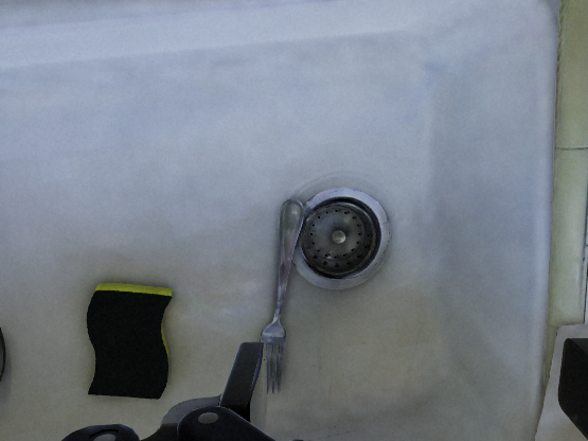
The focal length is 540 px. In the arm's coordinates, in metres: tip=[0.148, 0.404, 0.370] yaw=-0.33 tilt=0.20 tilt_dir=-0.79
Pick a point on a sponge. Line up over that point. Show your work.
Sponge: at (120, 306)
Going straight down, the gripper lands at: (272, 154)
Error right in the picture ≈ -0.153 m
Error up in the picture ≈ -0.138 m
Picture right, in the arm's axes = (cos(yaw), sin(yaw)) = (cos(-0.33), sin(-0.33)) = (0.946, -0.324)
Picture up, in the arm's axes = (-sin(yaw), cos(yaw)) = (0.324, 0.946)
Move = error right × picture right + error up × picture up = -0.153 × (0.946, -0.324) + (-0.138) × (0.324, 0.946) = (-0.189, -0.081) m
Goal = tip + move = (0.148, 0.404) + (-0.189, -0.081) = (-0.041, 0.323) m
Length of the move = √((-0.189)² + (-0.081)²) = 0.206 m
Lined up before the move (within 0.02 m)? 0.206 ≥ 0.02, so no
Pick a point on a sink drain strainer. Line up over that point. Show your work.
Sink drain strainer: at (338, 231)
Going straight down, the gripper lands at: (272, 154)
Error right in the picture ≈ 0.069 m
Error up in the picture ≈ -0.084 m
Picture right, in the arm's axes = (cos(yaw), sin(yaw)) = (cos(-0.33), sin(-0.33)) = (0.946, -0.324)
Picture up, in the arm's axes = (-sin(yaw), cos(yaw)) = (0.324, 0.946)
Move = error right × picture right + error up × picture up = 0.069 × (0.946, -0.324) + (-0.084) × (0.324, 0.946) = (0.038, -0.102) m
Goal = tip + move = (0.148, 0.404) + (0.038, -0.102) = (0.186, 0.302) m
Length of the move = √(0.038² + (-0.102)²) = 0.109 m
Lined up before the move (within 0.02 m)? 0.109 ≥ 0.02, so no
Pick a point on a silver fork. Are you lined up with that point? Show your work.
Silver fork: at (270, 333)
Going straight down, the gripper lands at: (272, 154)
Error right in the picture ≈ -0.007 m
Error up in the picture ≈ -0.192 m
Picture right, in the arm's axes = (cos(yaw), sin(yaw)) = (cos(-0.33), sin(-0.33)) = (0.946, -0.324)
Picture up, in the arm's axes = (-sin(yaw), cos(yaw)) = (0.324, 0.946)
Move = error right × picture right + error up × picture up = -0.007 × (0.946, -0.324) + (-0.192) × (0.324, 0.946) = (-0.069, -0.179) m
Goal = tip + move = (0.148, 0.404) + (-0.069, -0.179) = (0.079, 0.225) m
Length of the move = √((-0.069)² + (-0.179)²) = 0.192 m
Lined up (within 0.02 m)? 0.192 ≥ 0.02, so no
